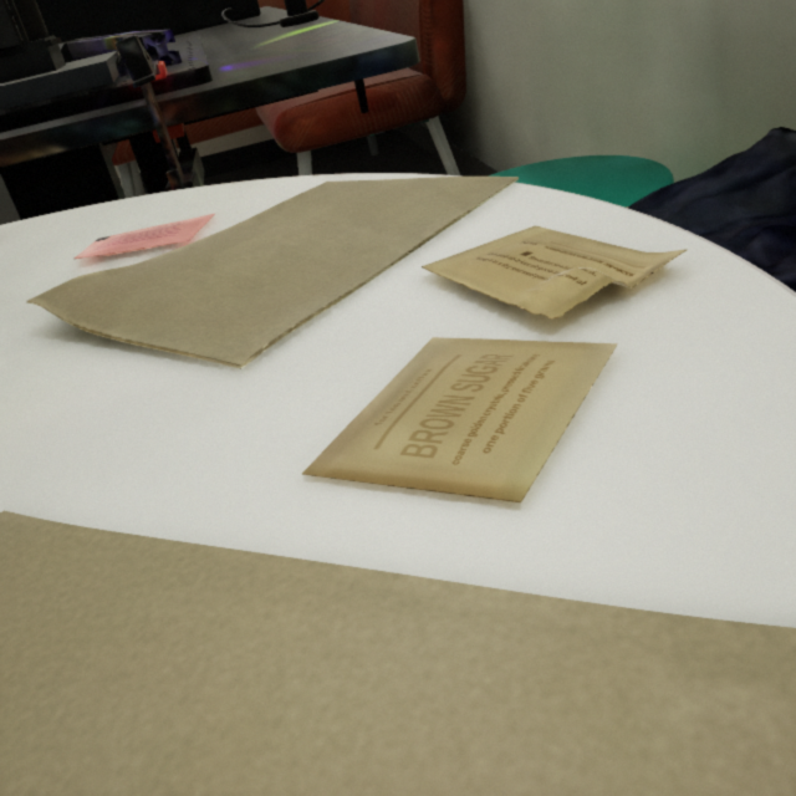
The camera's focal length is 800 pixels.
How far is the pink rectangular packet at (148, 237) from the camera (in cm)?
36.5
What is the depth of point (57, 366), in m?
0.257
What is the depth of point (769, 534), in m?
0.129
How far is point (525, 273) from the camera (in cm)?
23.3
